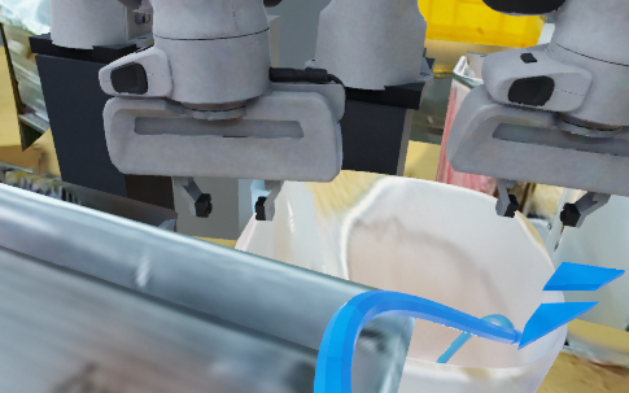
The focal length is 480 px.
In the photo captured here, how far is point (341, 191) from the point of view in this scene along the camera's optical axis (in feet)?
1.979

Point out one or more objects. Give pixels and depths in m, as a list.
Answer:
- blue hose (339,343): 0.152 m

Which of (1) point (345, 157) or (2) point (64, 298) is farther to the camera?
(1) point (345, 157)

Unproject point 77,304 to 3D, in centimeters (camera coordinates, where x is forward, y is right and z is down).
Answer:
(28.1, -13.9, 6.3)

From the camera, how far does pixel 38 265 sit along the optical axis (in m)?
0.309

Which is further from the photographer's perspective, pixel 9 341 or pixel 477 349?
pixel 477 349

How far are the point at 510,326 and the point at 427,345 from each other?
265 mm

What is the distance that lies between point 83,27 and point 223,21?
517 millimetres

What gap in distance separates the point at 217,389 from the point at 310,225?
0.385 metres

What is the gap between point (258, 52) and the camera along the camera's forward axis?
13.97 inches

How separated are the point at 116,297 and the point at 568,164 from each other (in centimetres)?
37.4

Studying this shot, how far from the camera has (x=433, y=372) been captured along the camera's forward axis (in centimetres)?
33.8

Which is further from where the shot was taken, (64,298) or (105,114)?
(105,114)

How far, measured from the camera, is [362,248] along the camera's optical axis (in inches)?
25.02

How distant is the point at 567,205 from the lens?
18.34 inches

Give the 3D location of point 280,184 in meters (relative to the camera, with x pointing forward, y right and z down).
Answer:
(0.416, -0.029, -0.010)

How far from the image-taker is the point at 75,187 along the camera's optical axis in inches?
31.53

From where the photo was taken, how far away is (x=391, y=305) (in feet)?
0.691
